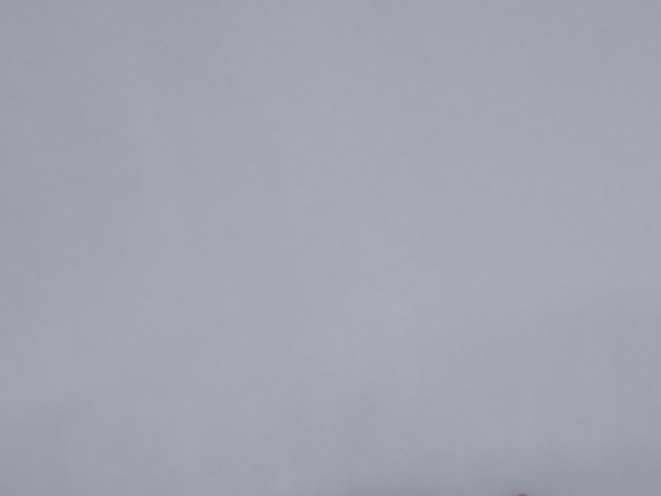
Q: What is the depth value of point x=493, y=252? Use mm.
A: 308 mm
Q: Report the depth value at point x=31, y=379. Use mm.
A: 275 mm
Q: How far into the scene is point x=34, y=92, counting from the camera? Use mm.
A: 317 mm
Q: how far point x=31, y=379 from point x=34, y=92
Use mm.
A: 92 mm
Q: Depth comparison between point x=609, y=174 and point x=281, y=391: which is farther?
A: Point x=609, y=174
